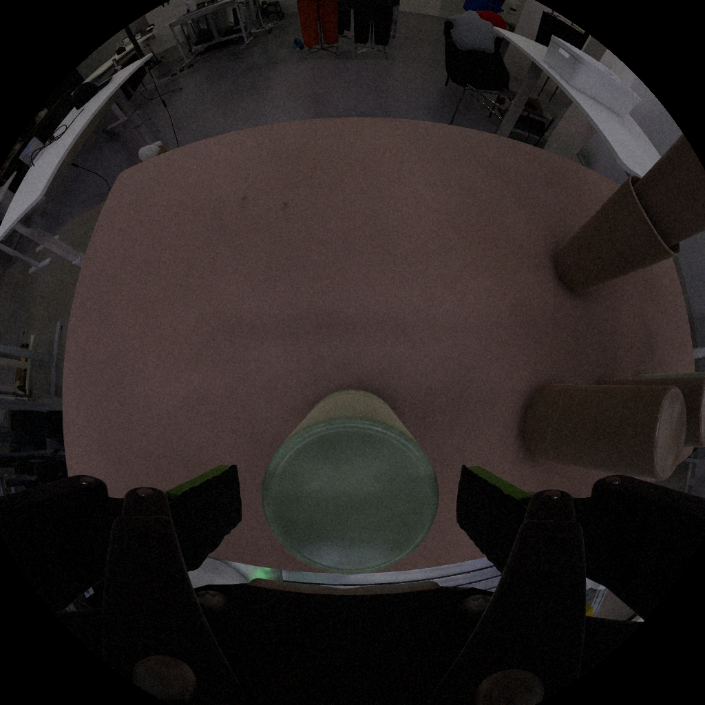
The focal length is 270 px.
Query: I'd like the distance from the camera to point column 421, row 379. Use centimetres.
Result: 25.4 centimetres
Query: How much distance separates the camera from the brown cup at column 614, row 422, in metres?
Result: 0.126 metres
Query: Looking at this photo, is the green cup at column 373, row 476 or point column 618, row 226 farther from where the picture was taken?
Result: point column 618, row 226
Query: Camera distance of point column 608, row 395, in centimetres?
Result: 14.5 centimetres
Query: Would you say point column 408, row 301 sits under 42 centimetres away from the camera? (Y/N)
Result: Y
